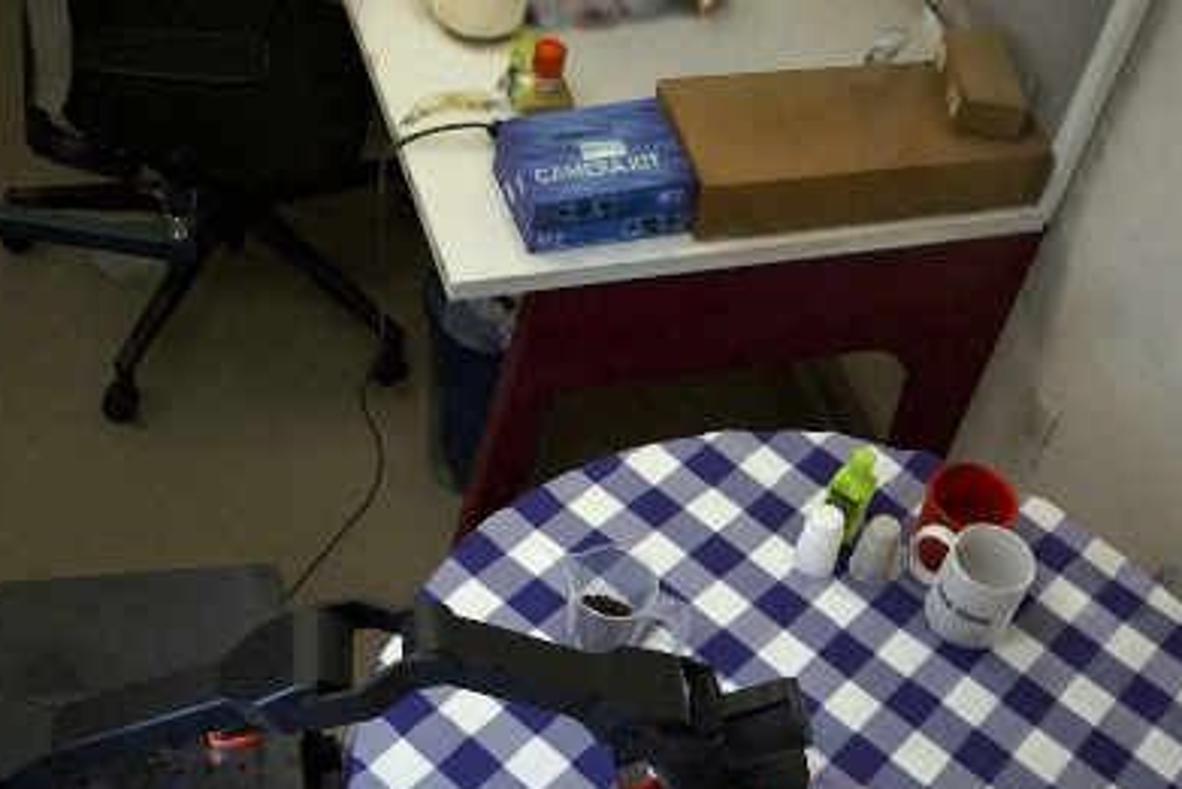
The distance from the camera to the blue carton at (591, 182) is 199 centimetres.
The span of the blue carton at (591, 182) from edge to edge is 20 centimetres.
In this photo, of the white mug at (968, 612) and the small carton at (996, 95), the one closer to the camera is the white mug.
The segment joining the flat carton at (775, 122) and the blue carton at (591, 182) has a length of 25 centimetres.
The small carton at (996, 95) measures 9 centimetres across.
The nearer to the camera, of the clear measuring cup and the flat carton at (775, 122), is the clear measuring cup.
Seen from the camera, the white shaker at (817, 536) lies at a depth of 172 centimetres.
